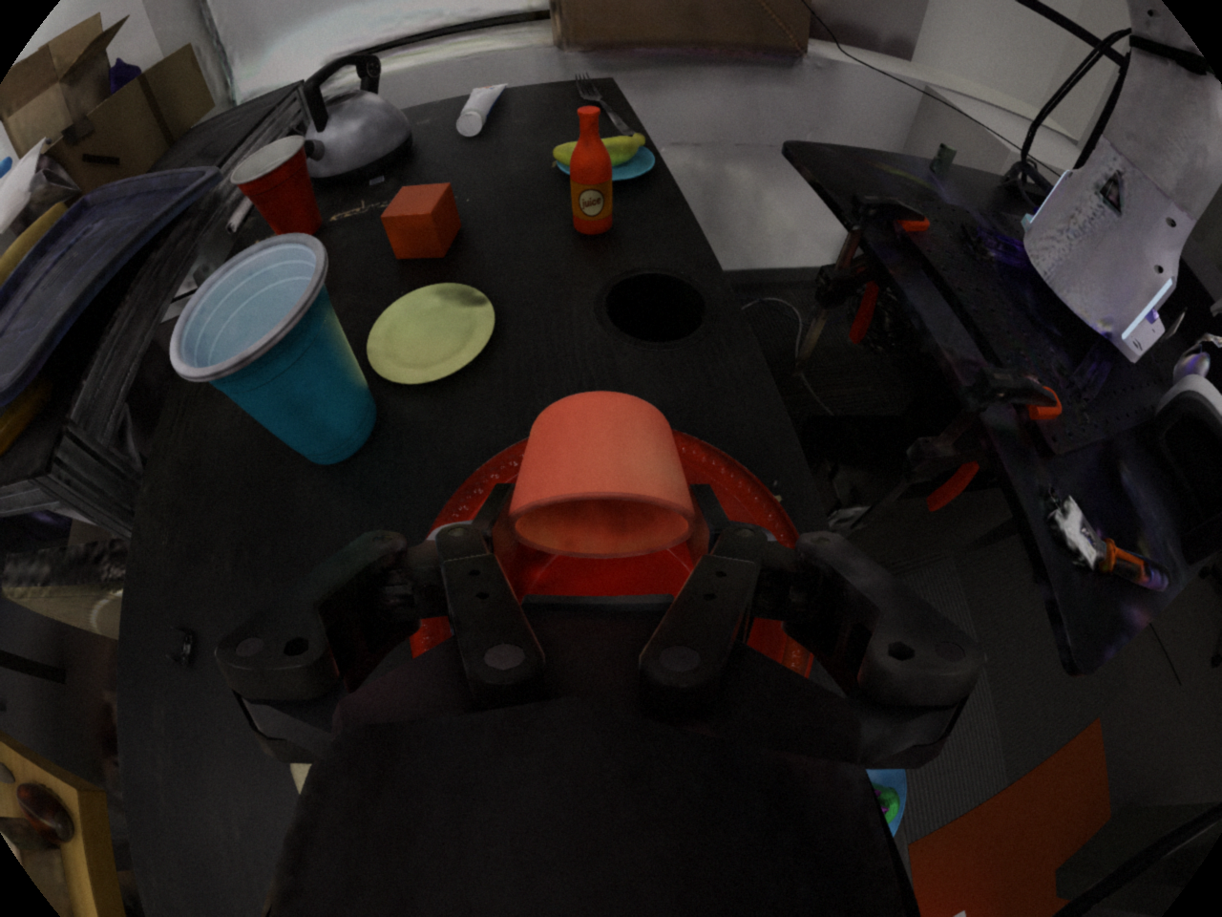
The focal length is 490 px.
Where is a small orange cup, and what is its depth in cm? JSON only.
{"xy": [576, 458], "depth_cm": 13.3}
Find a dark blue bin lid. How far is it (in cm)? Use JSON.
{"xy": [163, 195], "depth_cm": 33.0}
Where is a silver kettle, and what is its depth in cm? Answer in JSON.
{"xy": [354, 122], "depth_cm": 40.2}
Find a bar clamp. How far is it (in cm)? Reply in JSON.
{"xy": [833, 292], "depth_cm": 43.1}
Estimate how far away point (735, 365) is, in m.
0.318
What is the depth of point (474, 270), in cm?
36.5
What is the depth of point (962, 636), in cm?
7.1
